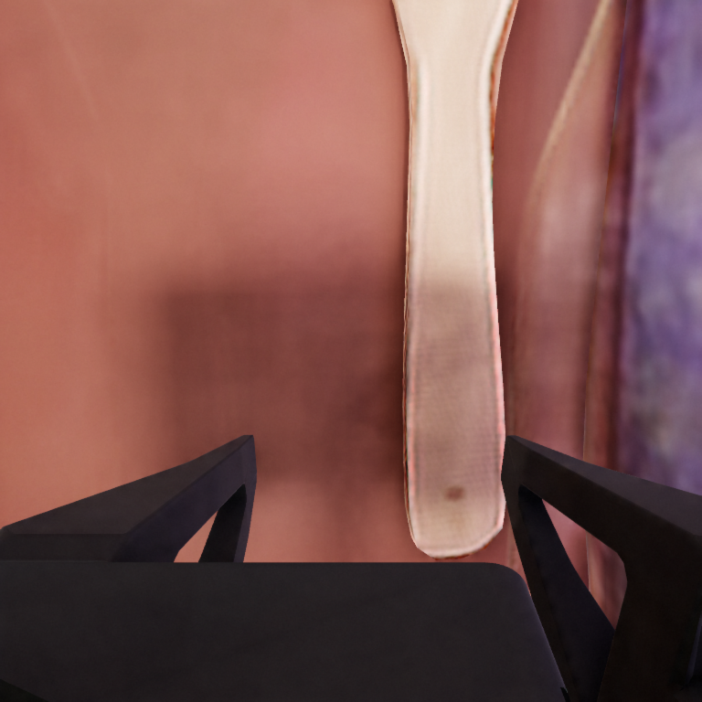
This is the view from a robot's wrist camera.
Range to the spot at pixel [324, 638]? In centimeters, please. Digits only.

5.9

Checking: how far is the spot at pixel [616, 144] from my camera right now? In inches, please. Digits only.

6.8

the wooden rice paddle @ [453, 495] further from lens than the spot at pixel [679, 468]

Yes.

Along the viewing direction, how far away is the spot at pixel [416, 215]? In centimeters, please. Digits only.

16.4

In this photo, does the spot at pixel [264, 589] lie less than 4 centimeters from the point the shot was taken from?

No.

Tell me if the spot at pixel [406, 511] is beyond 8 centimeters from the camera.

Yes.

